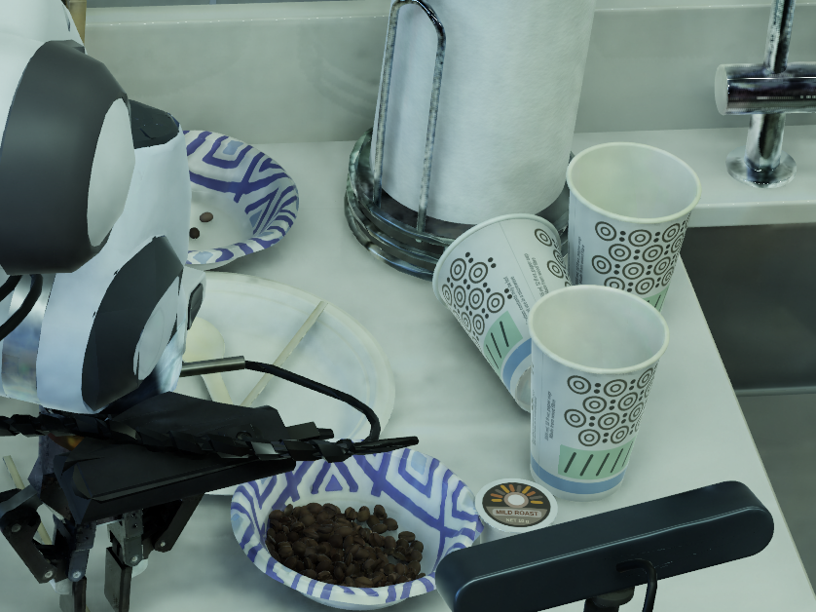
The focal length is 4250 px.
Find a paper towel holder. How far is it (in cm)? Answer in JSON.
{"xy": [360, 179], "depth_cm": 288.0}
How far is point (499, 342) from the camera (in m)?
2.727
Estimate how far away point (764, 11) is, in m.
2.966
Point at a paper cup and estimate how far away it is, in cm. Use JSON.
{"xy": [612, 341], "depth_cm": 268.0}
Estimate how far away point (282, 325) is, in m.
2.784
